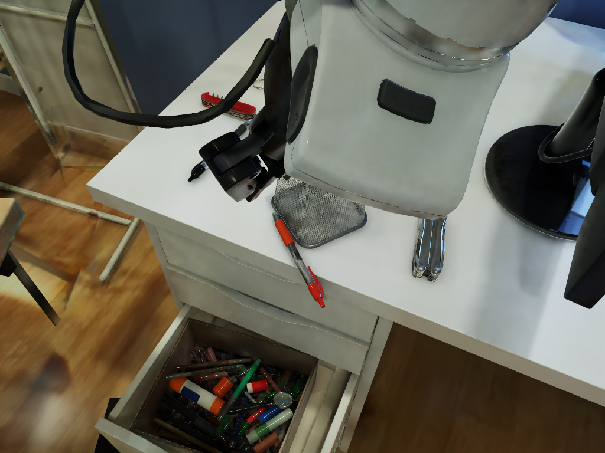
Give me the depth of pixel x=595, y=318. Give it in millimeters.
about 522 millimetres

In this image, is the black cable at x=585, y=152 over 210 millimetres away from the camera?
yes

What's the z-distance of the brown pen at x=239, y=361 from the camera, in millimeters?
about 818 millimetres

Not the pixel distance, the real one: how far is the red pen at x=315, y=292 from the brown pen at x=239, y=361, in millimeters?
about 359 millimetres

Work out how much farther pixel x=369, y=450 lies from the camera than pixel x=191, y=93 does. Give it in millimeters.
about 364 millimetres

